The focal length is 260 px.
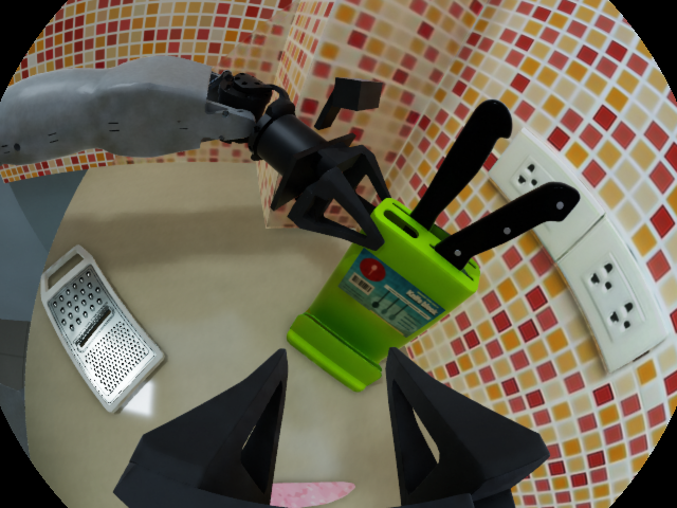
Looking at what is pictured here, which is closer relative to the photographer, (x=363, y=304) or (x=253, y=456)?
(x=253, y=456)

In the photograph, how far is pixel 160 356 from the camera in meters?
0.238

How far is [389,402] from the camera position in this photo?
0.095m

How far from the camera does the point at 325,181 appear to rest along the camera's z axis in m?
0.191

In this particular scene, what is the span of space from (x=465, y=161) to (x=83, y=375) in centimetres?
46.1

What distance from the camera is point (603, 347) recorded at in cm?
12.3

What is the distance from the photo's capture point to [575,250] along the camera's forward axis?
0.508ft

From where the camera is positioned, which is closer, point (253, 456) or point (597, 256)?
point (253, 456)

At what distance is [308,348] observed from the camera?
0.323m

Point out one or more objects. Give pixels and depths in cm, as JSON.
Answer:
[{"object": "white wall socket", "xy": [598, 291], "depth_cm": 13.4}, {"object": "green knife block", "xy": [360, 306], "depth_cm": 28.9}, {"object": "cleaver", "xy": [473, 157], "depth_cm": 16.8}]

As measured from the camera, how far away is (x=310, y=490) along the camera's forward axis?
20.7 cm

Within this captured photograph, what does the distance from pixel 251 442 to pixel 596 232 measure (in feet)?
0.893

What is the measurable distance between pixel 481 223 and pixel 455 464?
0.578 ft

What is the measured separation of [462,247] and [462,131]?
0.093 meters

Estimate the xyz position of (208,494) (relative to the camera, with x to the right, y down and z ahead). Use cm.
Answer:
(-2.3, 4.3, 2.7)

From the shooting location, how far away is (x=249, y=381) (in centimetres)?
7.2

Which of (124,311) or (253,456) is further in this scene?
(124,311)

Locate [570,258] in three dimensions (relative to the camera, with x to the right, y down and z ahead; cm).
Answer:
(20.5, 0.4, 16.0)
